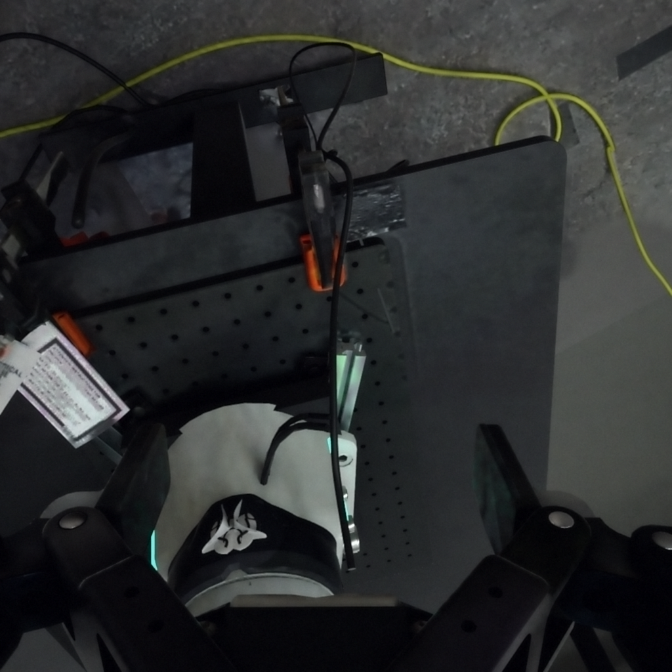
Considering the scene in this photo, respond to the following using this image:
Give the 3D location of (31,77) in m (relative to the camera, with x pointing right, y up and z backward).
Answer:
(-0.524, 0.445, -1.034)

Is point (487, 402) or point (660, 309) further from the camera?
point (660, 309)

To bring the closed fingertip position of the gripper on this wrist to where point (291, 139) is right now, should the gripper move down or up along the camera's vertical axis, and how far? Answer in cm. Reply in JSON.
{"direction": "up", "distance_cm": 18.0}

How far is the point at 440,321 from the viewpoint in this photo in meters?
0.532

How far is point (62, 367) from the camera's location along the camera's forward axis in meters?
0.434

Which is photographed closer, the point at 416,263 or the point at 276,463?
the point at 276,463

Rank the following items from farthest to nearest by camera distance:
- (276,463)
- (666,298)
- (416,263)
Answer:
(666,298) > (416,263) > (276,463)

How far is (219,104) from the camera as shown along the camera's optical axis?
1029 millimetres

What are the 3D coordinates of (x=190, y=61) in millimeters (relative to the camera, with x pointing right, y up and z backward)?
(-257, 486, -1062)

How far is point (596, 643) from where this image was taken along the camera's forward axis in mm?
627

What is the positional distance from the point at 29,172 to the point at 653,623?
1.244m

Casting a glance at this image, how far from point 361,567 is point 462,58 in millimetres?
932

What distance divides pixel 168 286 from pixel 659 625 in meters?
0.410

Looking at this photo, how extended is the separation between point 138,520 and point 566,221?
140.9 cm

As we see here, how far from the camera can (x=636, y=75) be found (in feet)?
3.992

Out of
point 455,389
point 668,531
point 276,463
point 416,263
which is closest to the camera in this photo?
point 668,531

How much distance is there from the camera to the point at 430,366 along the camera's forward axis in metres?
0.561

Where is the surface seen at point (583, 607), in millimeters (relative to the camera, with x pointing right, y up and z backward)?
(50, -55, -121)

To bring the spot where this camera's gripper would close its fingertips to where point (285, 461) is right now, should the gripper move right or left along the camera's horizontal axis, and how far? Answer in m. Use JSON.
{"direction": "left", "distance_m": 0.034}

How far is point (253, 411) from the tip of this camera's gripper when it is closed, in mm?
292

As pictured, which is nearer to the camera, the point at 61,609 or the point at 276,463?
the point at 61,609

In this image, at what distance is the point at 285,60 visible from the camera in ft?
3.569

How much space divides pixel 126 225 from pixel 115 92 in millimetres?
260

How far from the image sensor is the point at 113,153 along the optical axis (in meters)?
1.044

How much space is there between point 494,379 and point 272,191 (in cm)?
77.8

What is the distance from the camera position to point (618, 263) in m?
1.486

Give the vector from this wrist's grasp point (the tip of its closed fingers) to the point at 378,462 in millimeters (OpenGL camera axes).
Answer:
(47, -99, -425)
